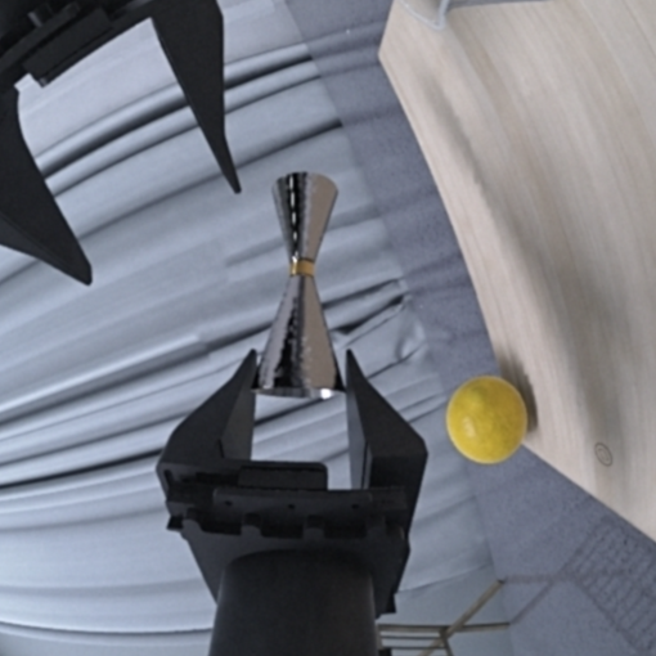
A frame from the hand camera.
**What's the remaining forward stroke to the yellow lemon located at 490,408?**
35mm

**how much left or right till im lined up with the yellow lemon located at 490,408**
130mm to the right

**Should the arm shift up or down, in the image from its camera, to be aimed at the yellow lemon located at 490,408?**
Down

